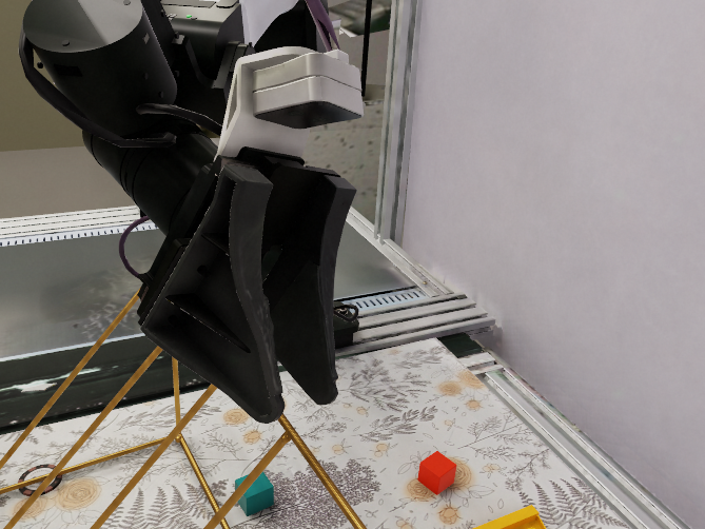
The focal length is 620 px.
Along the camera's viewing axis, pixel [475, 81] is 89.7 cm out.
Between pixel [478, 111] and the red cube at [436, 478], the object deeper in the scene is pixel [478, 111].
Out of pixel [384, 332] and pixel [25, 441], closest to the camera is pixel [25, 441].
Pixel [568, 441] lies at roughly 71.0 cm from the camera.
Of pixel [535, 424] and pixel [90, 497], the shallower in depth is pixel [90, 497].
